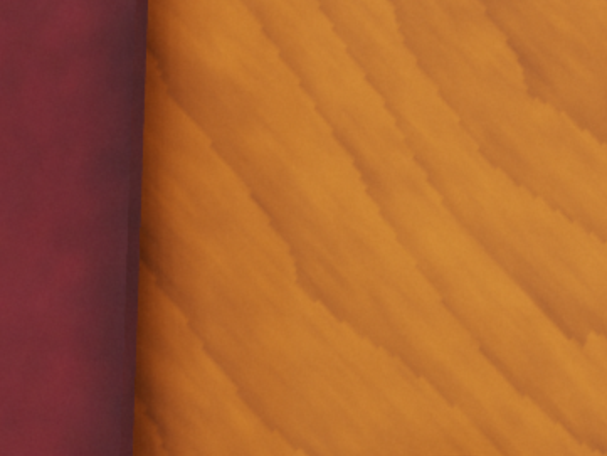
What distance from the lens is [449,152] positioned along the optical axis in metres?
0.172

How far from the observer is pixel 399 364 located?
0.551ft

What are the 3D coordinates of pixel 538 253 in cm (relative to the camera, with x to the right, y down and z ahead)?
(2.0, 0.2, 17.2)

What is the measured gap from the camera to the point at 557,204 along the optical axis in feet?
0.567

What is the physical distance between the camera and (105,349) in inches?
6.12

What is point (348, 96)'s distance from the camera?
171 mm

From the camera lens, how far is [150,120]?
0.550 feet

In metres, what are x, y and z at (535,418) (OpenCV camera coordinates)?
(0.019, 0.016, 0.169)

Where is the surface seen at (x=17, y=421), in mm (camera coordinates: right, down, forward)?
(-22, 15, 153)

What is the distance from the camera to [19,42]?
0.158m

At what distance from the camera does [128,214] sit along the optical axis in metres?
0.158

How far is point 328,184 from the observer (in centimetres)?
17.0
